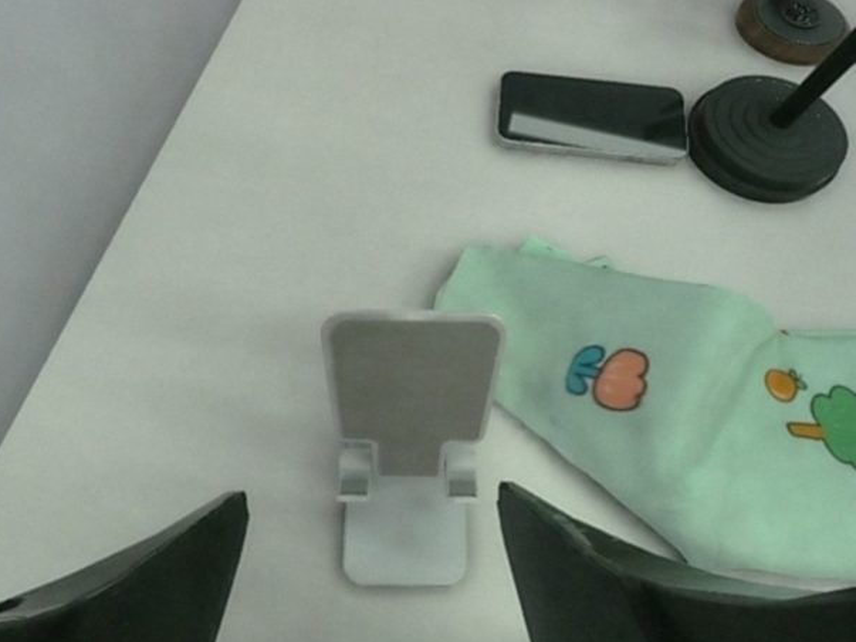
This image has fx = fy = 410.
how much further does the gripper need to advance to be level with the black phone at x=547, y=111
Use m. A rough figure will do. Tell me briefly.
=> Around 0.28m forward.
Which way, and how far, should the hand shift sideways to be centered on the black phone at x=547, y=111 (m)? A rough figure will do. Tell me briefly.
=> Around 0.14m right.
How far is point x=47, y=3 from where the picture was taken (m)? A rough figure will do. Tell me briefly.
=> 0.25m.
gripper to the black phone stand at x=775, y=125: go left or go right? Answer in a sentence.
=> The answer is right.
Point x=227, y=333 sits on which side of the fingers, left or right? Tell me briefly.
=> Going by the photo, left.
gripper to point x=47, y=3: go left or go right? Tell me briefly.
=> Left, I think.
distance from fingertips to point x=642, y=368 (m)? A rough figure will do. Tell me briefly.
=> roughly 0.16m
